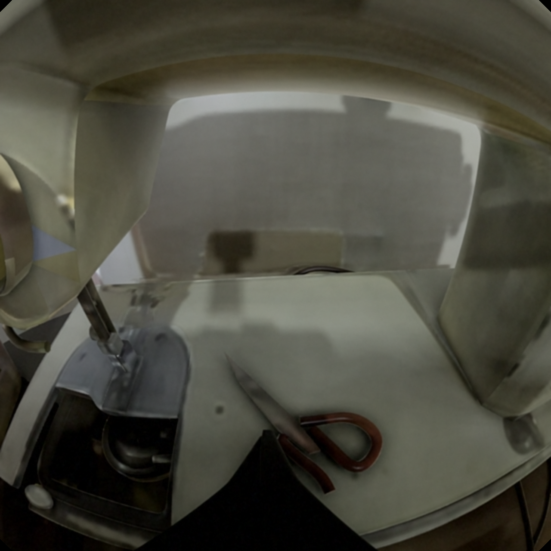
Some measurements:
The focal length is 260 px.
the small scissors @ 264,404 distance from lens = 104 mm.
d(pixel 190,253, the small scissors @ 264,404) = 239 mm.
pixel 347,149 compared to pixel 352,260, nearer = Pixel 347,149.
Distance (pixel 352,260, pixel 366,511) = 282 mm.
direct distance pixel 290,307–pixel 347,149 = 182 mm.
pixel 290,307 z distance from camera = 164 mm.
